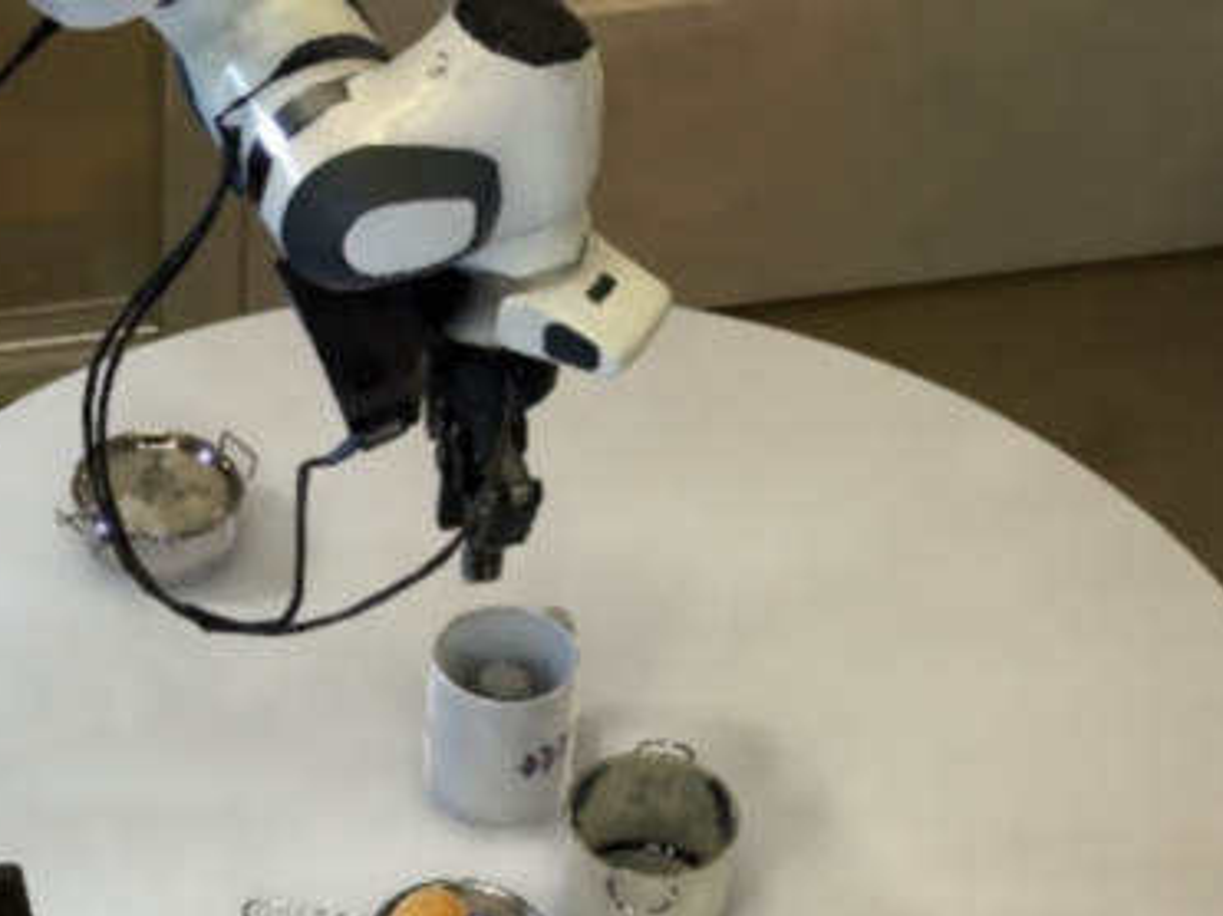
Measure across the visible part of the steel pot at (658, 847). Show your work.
True size: about 9.1 cm
Edge pixels: (564, 844), (731, 851)
Apparent size = sqrt((731 - 564)^2 + (851 - 844)^2) = 167 px
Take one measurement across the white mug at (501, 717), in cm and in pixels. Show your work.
True size: about 12.4 cm
Edge pixels: (495, 829), (508, 607)
Apparent size = sqrt((508 - 495)^2 + (829 - 607)^2) = 222 px
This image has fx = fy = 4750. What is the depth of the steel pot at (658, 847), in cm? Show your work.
Distance = focal length * true size / apparent size = 4750 * 9.1 / 167 = 258.8 cm
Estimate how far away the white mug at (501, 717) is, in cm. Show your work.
Distance = focal length * true size / apparent size = 4750 * 12.4 / 222 = 265.3 cm
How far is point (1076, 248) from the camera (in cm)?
424.5
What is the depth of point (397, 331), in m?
2.404
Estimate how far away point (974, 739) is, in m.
2.730
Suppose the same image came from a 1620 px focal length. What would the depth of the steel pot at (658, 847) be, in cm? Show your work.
Distance = focal length * true size / apparent size = 1620 * 9.1 / 167 = 88.3 cm
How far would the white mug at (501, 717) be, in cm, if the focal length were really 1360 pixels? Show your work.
Distance = focal length * true size / apparent size = 1360 * 12.4 / 222 = 76.0 cm
